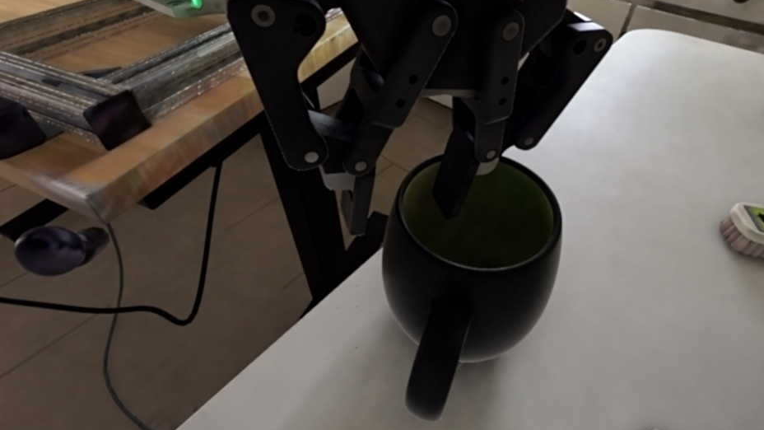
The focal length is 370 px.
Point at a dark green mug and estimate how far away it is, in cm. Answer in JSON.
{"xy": [444, 291], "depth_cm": 17.1}
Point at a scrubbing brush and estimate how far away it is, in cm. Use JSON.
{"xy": [749, 222], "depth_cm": 30.1}
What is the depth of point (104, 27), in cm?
44.5
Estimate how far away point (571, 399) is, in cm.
22.5
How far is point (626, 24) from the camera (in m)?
1.087
